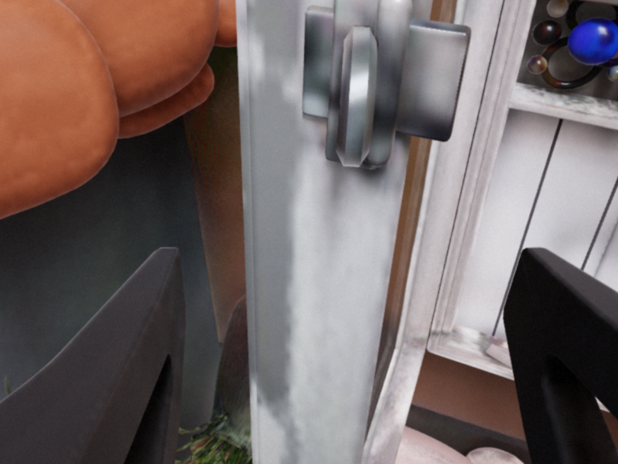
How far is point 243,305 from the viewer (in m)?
0.495

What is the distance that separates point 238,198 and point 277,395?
368mm

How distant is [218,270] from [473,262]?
0.756ft

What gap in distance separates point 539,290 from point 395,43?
43mm

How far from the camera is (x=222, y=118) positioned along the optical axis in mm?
431

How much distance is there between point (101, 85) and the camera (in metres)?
0.208

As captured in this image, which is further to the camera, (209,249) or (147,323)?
(209,249)

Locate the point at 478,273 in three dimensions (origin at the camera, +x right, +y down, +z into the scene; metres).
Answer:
(0.090, 0.022, 0.365)

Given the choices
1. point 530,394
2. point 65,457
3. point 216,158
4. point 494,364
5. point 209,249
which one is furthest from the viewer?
point 209,249

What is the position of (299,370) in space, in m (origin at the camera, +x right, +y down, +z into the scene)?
(-0.001, 0.021, 0.102)

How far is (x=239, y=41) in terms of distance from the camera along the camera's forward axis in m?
0.071

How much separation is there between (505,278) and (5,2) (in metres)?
0.273

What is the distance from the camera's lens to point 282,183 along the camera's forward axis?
80mm

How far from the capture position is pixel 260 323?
99 millimetres

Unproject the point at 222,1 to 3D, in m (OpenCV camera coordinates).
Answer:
(-0.041, -0.110, 0.313)

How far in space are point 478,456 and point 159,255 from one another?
51.7cm

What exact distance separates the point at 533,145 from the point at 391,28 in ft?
0.871

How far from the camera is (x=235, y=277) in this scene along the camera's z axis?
0.523 meters

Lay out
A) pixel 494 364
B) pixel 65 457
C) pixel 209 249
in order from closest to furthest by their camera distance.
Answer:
pixel 65 457 → pixel 494 364 → pixel 209 249

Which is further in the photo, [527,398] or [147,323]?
[527,398]

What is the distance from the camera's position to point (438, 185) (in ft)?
1.018

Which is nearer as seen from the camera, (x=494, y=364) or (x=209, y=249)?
(x=494, y=364)

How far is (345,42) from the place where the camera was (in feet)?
0.200
